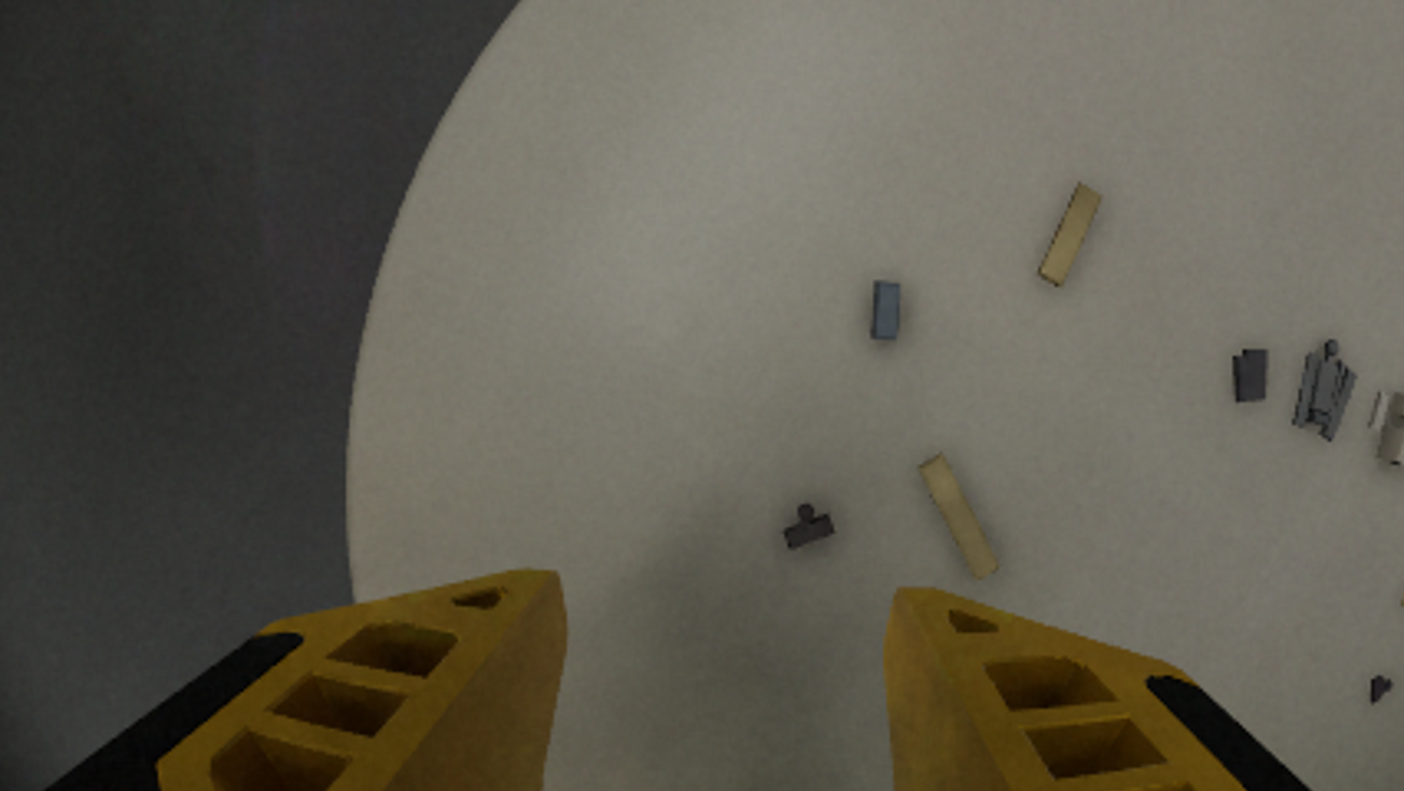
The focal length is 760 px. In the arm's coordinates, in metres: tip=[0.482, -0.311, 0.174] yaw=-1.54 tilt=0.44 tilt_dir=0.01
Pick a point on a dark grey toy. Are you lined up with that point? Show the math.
Dark grey toy: at (1329, 387)
Spot straight below the gripper: (735, 421)
Error right in the image ≈ 0.265 m
Error up in the image ≈ 0.021 m
Image right, in the arm's axes = (cos(yaw), sin(yaw)) = (cos(-1.54), sin(-1.54)) = (0.031, -1.000)
Image up, in the arm's axes = (-sin(yaw), cos(yaw)) = (1.000, 0.031)
Move = error right · image right + error up · image up = 0.265 · (0.031, -1.000) + 0.021 · (1.000, 0.031) = (0.029, -0.264) m
New position = tip + move = (0.482, -0.311) + (0.029, -0.264) = (0.511, -0.575) m
Distance to move = √(0.029² + (-0.264)²) = 0.266 m
Lined up (within 0.02 m)? 0.266 ≥ 0.02, so no
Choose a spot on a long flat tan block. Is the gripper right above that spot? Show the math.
Long flat tan block: at (987, 561)
Spot straight below the gripper: (735, 421)
Error right in the image ≈ 0.097 m
Error up in the image ≈ -0.051 m
Image right, in the arm's axes = (cos(yaw), sin(yaw)) = (cos(-1.54), sin(-1.54)) = (0.031, -1.000)
Image up, in the arm's axes = (-sin(yaw), cos(yaw)) = (1.000, 0.031)
Move = error right · image right + error up · image up = 0.097 · (0.031, -1.000) + (-0.051) · (1.000, 0.031) = (-0.048, -0.099) m
New position = tip + move = (0.482, -0.311) + (-0.048, -0.099) = (0.434, -0.410) m
Distance to move = √((-0.048)² + (-0.099)²) = 0.110 m
Lined up (within 0.02 m)? 0.110 ≥ 0.02, so no
